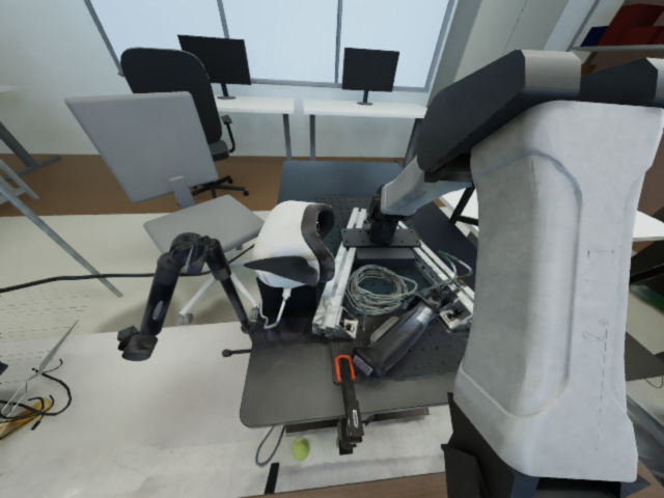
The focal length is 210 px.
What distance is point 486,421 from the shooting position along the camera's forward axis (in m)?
0.117

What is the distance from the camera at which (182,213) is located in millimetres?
1106

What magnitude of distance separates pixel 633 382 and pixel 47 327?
9.991ft

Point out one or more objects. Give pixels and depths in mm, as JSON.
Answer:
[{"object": "headset", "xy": [293, 263], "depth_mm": 280}]

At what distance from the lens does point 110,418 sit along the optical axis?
85.0cm

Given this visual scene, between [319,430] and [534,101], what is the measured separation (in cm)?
112.3

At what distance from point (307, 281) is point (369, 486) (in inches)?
11.50

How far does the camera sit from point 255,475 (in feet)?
2.480

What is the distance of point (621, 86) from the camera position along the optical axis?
107mm

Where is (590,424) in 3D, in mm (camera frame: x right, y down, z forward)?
(123, 83, 99)

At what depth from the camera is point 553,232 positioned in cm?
10.1

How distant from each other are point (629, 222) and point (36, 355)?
188.5 centimetres

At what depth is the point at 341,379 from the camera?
0.323m

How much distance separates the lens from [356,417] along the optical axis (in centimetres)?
27.0

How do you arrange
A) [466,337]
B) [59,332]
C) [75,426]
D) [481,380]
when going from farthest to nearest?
1. [59,332]
2. [75,426]
3. [466,337]
4. [481,380]

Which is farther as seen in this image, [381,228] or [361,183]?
[361,183]

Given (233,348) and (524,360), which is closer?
(524,360)

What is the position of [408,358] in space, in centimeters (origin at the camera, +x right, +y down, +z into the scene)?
(13.2, 18.9, 36.1)
